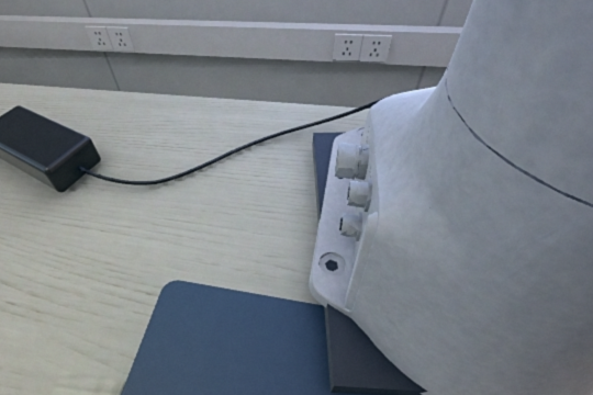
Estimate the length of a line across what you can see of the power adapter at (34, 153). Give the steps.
Real size ≈ 5.4 cm
Endpoints: (24, 172), (53, 120)
Size in the image = √((53 - 24)² + (172 - 120)²) = 60 px
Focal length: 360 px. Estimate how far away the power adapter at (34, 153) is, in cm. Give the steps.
Distance from the camera = focal length × real size / size in the image = 360 × 5.4 / 60 = 32.4 cm
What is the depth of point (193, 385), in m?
0.210
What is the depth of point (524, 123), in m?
0.096
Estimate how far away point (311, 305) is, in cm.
23.5
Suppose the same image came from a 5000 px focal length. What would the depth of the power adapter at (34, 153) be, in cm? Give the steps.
Distance from the camera = focal length × real size / size in the image = 5000 × 5.4 / 60 = 450.0 cm
